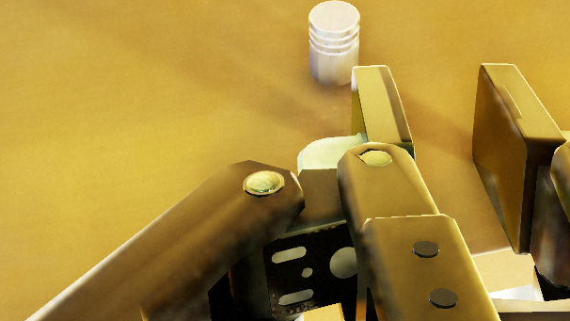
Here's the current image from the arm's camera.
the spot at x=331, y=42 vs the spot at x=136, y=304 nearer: spot at x=136, y=304
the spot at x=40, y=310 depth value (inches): 4
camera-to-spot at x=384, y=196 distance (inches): 4
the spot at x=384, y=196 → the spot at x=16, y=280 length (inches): 3
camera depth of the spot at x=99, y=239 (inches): 6
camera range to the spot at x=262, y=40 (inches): 8
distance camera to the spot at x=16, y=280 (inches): 6
